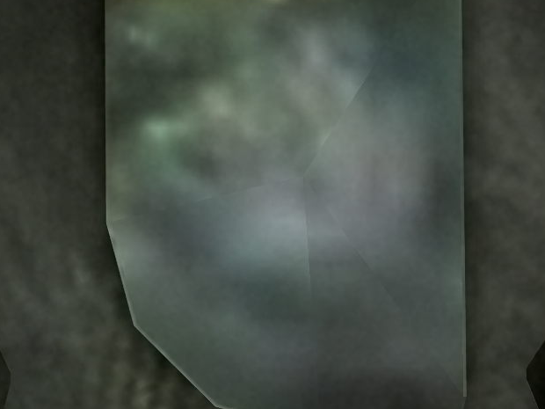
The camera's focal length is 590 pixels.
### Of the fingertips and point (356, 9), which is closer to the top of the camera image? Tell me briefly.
Point (356, 9) is closer to the top edge than the fingertips.

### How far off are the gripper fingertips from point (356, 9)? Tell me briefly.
0.053 m, roughly.

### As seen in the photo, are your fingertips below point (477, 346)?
No.

